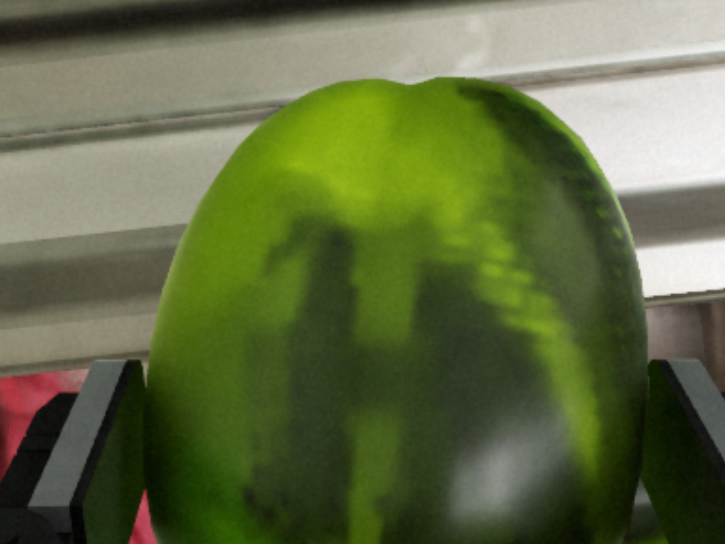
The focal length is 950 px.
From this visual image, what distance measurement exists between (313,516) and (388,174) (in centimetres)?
5.2

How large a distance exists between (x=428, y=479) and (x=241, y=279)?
0.128 feet

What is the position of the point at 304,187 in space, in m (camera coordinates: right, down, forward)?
(-0.009, -0.013, 0.143)

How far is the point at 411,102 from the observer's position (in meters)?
0.158

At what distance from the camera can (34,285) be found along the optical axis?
0.283 meters

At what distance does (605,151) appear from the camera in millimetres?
276

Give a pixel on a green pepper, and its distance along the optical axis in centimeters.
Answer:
(336,507), 12.4 centimeters

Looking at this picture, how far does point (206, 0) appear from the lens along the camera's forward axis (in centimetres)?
29.2

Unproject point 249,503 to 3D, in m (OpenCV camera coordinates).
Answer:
(-0.015, 0.030, 0.125)

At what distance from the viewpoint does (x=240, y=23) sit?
10.92 inches

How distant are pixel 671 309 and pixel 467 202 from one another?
394 mm

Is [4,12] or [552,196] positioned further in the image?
[4,12]

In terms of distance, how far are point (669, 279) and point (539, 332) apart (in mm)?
172

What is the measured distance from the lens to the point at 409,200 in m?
0.139

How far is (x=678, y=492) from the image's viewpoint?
0.138 meters

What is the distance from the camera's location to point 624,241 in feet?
0.486

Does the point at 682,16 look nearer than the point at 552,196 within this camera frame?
No
